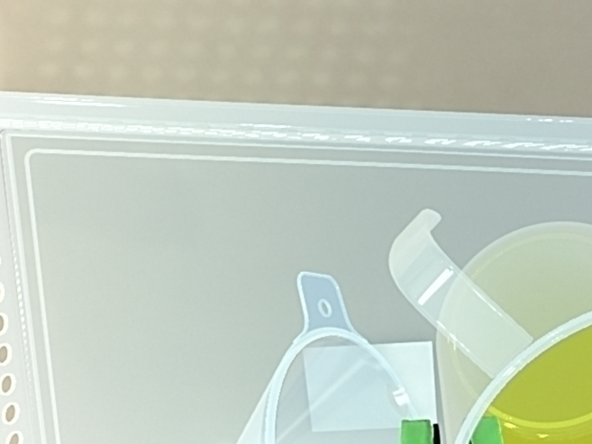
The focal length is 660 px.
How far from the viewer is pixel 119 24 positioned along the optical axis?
252 mm

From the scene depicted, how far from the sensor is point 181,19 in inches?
9.75

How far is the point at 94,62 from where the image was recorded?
255 millimetres

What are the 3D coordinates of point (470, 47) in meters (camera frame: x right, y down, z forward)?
(0.062, -0.060, 0.233)

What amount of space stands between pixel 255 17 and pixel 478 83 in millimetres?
80

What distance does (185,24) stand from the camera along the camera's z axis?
9.76 inches

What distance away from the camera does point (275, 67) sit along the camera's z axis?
0.245 metres

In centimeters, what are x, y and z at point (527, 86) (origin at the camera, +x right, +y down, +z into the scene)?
(8.2, -4.8, 23.1)

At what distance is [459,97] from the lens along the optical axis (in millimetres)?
236

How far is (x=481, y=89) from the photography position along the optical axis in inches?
9.21

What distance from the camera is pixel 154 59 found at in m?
0.251

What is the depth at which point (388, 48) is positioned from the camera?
0.237 meters

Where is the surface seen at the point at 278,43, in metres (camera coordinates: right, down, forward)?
(-0.004, -0.061, 0.243)

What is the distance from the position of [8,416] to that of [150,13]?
168mm
